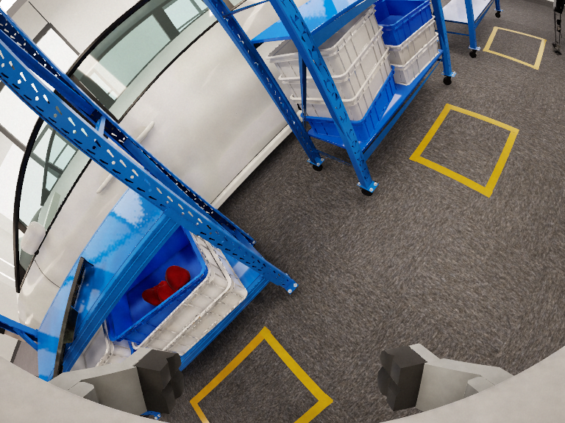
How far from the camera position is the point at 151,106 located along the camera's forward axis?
49.73 inches

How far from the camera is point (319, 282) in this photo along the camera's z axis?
1233mm

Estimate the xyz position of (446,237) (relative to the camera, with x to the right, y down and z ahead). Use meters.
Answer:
(0.746, 0.119, 1.033)

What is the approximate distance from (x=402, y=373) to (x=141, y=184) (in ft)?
2.221

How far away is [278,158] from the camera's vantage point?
1857 millimetres

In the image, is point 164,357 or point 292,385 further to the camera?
point 292,385

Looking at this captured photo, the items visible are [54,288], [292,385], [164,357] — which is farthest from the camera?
[54,288]

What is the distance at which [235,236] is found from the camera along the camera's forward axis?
1375 mm

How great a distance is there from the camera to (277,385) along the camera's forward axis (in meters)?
1.037

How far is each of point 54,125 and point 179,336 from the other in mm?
882

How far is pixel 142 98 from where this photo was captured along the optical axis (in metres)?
1.249

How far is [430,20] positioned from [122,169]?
1631 mm

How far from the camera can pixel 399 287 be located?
1.035m

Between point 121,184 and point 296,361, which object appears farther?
point 121,184

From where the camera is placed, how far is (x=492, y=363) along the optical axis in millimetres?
668

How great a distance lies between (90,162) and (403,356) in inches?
65.37

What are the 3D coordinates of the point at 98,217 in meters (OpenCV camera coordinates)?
(-1.079, 0.032, 1.291)

